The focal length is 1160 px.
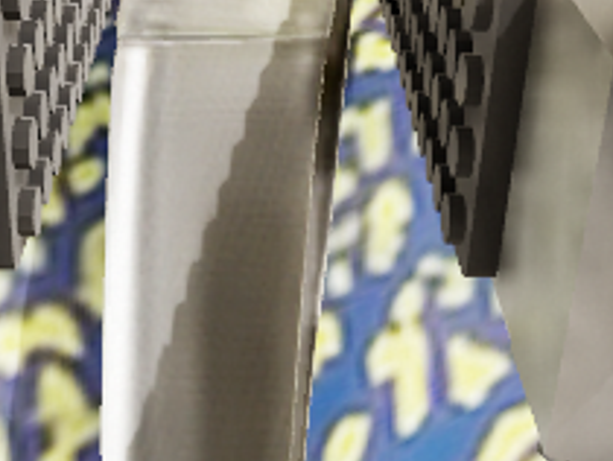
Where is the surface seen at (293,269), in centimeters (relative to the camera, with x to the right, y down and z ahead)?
(-0.1, 0.4, 11.4)

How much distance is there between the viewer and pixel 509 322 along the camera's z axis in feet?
0.227

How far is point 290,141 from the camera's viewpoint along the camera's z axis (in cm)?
11.6

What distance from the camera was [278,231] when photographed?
0.376 feet

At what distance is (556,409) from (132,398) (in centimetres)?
5.9

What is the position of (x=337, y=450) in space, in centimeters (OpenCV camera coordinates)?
(0.4, 2.7, 14.6)

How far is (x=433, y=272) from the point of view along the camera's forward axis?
0.475 ft

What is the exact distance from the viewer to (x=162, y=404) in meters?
0.111

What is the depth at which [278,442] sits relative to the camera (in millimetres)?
111

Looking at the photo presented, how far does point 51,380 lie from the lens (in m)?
0.141

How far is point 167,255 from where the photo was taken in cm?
11.4
